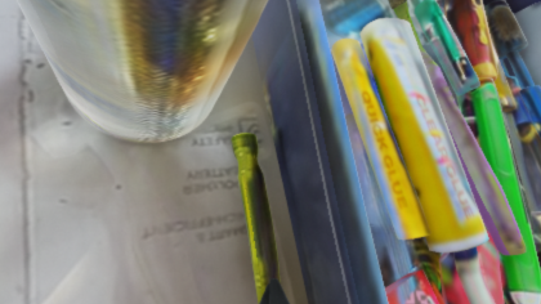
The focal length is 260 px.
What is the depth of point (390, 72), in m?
0.134
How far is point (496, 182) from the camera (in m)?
0.145
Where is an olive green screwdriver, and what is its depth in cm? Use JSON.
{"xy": [258, 249], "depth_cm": 11.4}
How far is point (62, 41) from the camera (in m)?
0.066
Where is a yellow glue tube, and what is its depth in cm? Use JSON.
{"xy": [396, 175], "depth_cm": 12.4}
